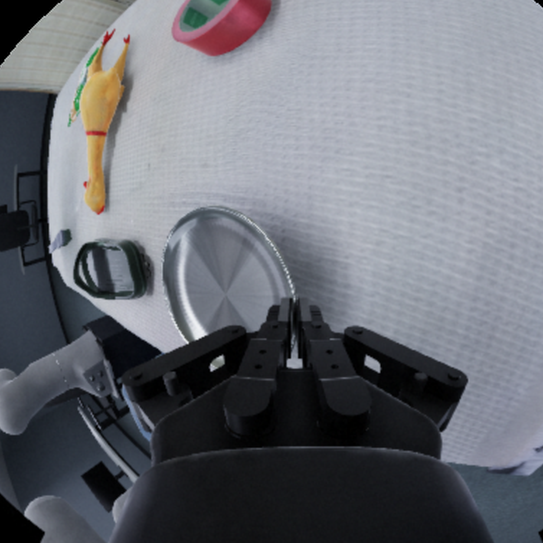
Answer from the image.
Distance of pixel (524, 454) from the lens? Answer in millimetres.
117 millimetres
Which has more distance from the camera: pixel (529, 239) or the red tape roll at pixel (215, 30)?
the red tape roll at pixel (215, 30)
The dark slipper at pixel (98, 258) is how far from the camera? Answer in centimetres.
41.2 centimetres
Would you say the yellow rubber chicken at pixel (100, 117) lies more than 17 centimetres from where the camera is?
yes
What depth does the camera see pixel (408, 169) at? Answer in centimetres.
15.1 centimetres
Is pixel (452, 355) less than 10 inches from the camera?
yes
